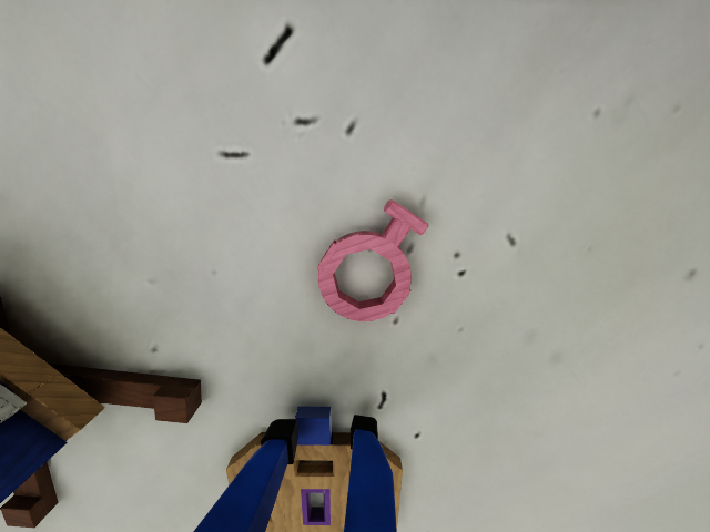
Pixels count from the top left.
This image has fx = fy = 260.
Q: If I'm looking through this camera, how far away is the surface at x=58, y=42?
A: 3.3 in.
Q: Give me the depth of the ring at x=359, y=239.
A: 3.8 in.
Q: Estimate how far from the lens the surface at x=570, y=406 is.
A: 5.1 in.
